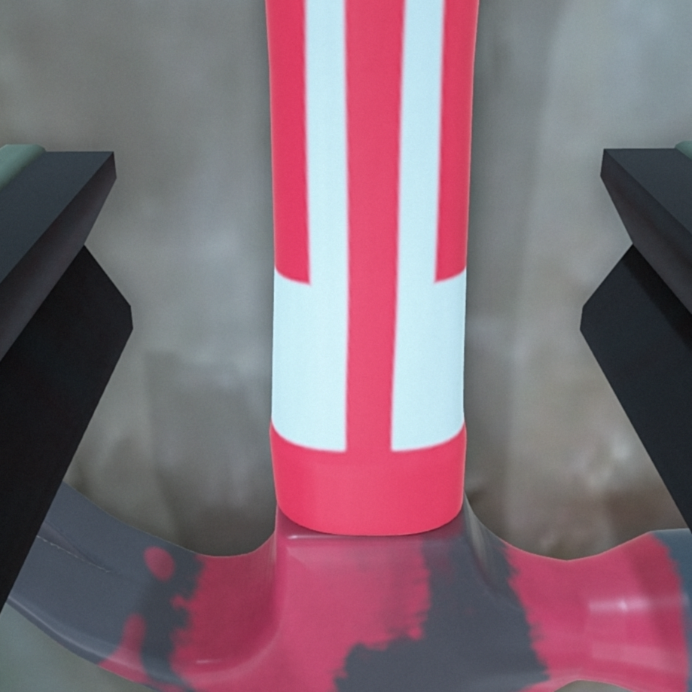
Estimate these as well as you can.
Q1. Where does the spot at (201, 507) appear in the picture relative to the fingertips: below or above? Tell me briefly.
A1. In the picture, the spot at (201, 507) is below the fingertips.

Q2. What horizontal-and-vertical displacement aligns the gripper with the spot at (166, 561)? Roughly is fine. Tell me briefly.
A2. Approximately 3 centimetres left and 5 centimetres down.

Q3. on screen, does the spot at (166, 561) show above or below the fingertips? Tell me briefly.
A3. The spot at (166, 561) appears below the fingertips in the photo.

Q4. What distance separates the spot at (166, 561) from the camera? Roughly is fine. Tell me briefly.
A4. Maybe 13 centimetres.

